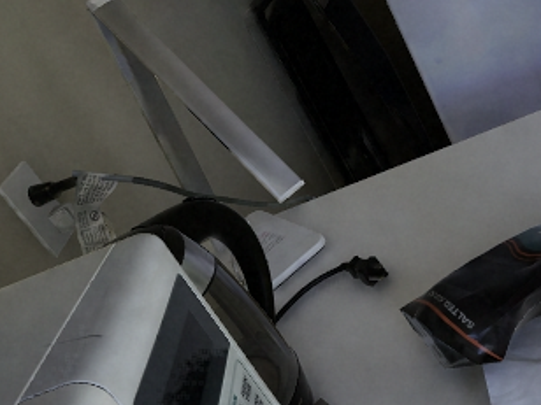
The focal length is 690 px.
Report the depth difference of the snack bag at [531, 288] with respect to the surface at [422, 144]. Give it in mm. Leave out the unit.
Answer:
-1598
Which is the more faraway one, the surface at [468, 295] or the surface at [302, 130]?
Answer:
surface at [302, 130]
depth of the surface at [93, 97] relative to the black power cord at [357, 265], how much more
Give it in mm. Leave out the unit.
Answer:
309
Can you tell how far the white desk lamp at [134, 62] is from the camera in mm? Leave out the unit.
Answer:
819
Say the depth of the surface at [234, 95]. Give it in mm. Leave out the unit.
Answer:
1593
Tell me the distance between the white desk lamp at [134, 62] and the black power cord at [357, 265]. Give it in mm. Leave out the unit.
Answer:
356
